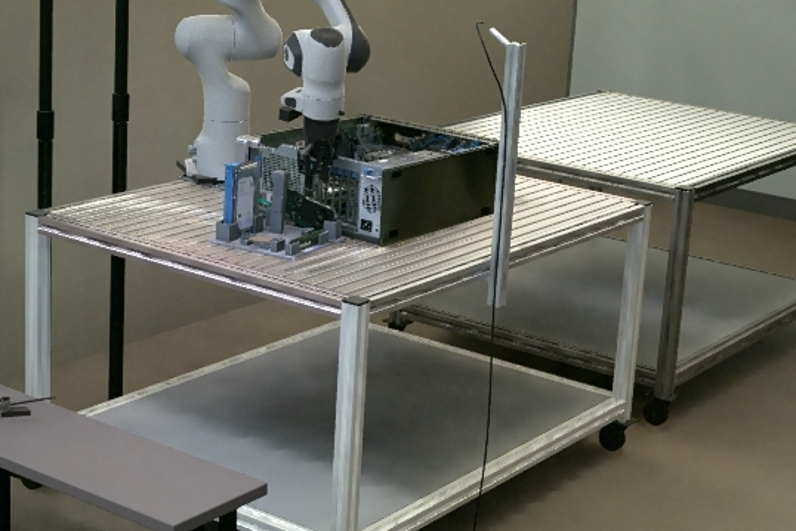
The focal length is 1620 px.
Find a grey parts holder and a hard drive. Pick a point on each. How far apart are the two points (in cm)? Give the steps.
Grey parts holder: pixel (290, 252), depth ~ 331.2 cm
Hard drive: pixel (241, 209), depth ~ 341.4 cm
Difference across the image ~ 14.2 cm
Depth difference = 341.4 - 331.2 = 10.2 cm
Total distance = sqrt(difference across the image**2 + depth difference**2) = sqrt(14.2**2 + 10.2**2) = 17.5 cm
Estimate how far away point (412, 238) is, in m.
3.52
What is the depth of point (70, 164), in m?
4.41
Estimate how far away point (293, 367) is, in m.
4.18
